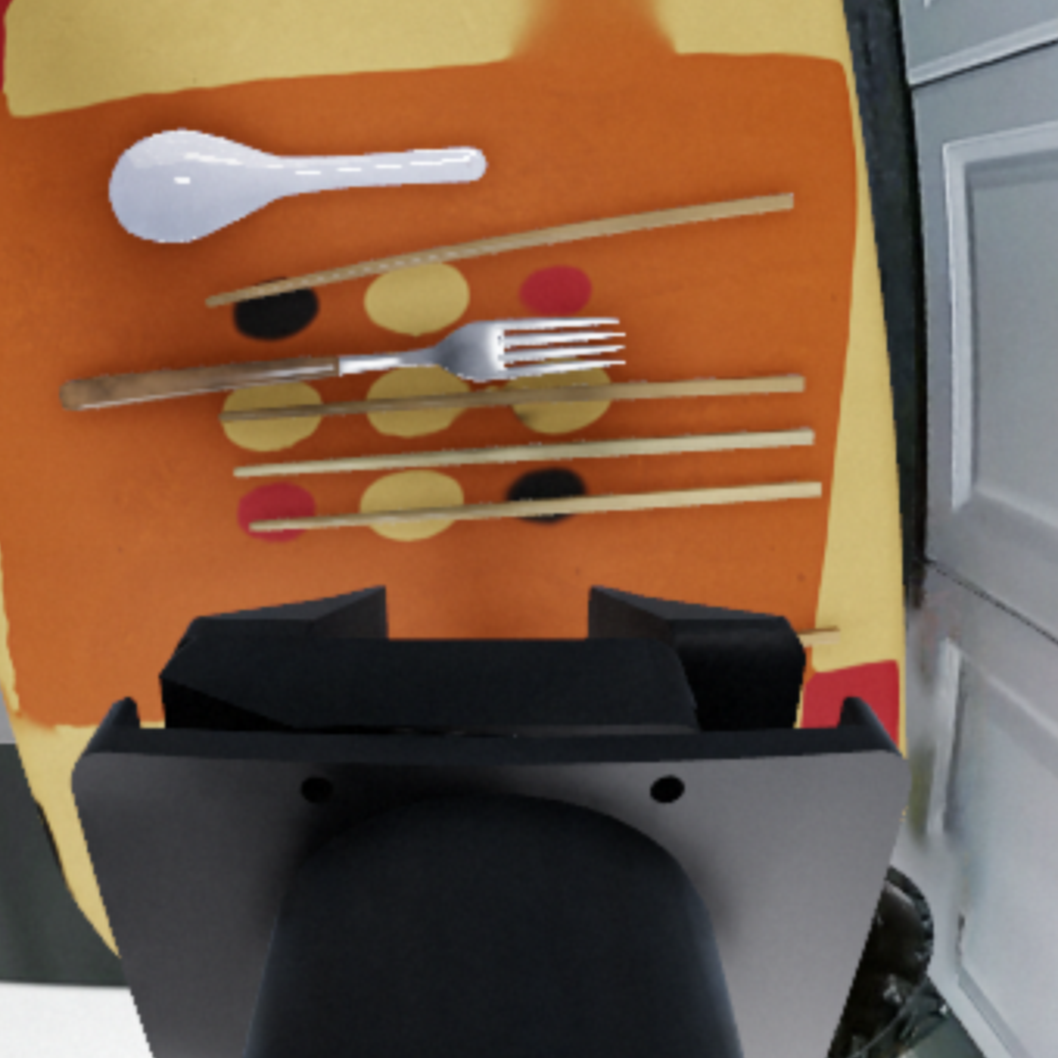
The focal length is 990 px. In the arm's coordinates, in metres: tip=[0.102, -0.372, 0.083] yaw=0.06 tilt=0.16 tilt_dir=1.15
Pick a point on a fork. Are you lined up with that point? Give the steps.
Fork: pixel (490, 362)
Going straight down, the gripper lands at: (452, 466)
Offset right in the picture: about 0.014 m
Offset up in the picture: about 0.040 m
Picture right, in the arm's axes = (cos(yaw), sin(yaw)) = (cos(0.06), sin(0.06)) = (0.998, 0.060)
Picture up, in the arm's axes = (-sin(yaw), cos(yaw)) = (-0.060, 0.998)
Move = offset right * picture right + offset up * picture up = 0.014 * (0.998, 0.060) + 0.040 * (-0.060, 0.998) = (0.012, 0.041) m
New position = tip + move = (0.102, -0.372) + (0.012, 0.041) = (0.114, -0.331) m
Distance to move = sqrt(0.012^2 + 0.041^2) = 0.043 m
Lined up (within 0.02 m)? 0.043 >= 0.02, so no
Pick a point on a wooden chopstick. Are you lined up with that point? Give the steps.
Wooden chopstick: pixel (602, 505)
Going straight down, the gripper lands at: (452, 466)
Offset right in the picture: about 0.058 m
Offset up in the picture: about -0.016 m
Picture right, in the arm's axes = (cos(yaw), sin(yaw)) = (cos(0.06), sin(0.06)) = (0.998, 0.060)
Picture up, in the arm's axes = (-sin(yaw), cos(yaw)) = (-0.060, 0.998)
Move = offset right * picture right + offset up * picture up = 0.058 * (0.998, 0.060) + (-0.016) * (-0.060, 0.998) = (0.059, -0.012) m
New position = tip + move = (0.102, -0.372) + (0.059, -0.012) = (0.161, -0.384) m
Distance to move = sqrt(0.059^2 + (-0.012)^2) = 0.060 m
Lined up (within 0.02 m)? 0.060 >= 0.02, so no
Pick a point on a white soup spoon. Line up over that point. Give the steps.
White soup spoon: pixel (203, 166)
Going straight down, the gripper lands at: (452, 466)
Offset right in the picture: about -0.094 m
Offset up in the picture: about 0.118 m
Picture right, in the arm's axes = (cos(yaw), sin(yaw)) = (cos(0.06), sin(0.06)) = (0.998, 0.060)
Picture up, in the arm's axes = (-sin(yaw), cos(yaw)) = (-0.060, 0.998)
Move = offset right * picture right + offset up * picture up = -0.094 * (0.998, 0.060) + 0.118 * (-0.060, 0.998) = (-0.101, 0.112) m
New position = tip + move = (0.102, -0.372) + (-0.101, 0.112) = (0.001, -0.260) m
Distance to move = sqrt((-0.101)^2 + 0.112^2) = 0.151 m
Lined up before moving (within 0.02 m)? 0.151 >= 0.02, so no
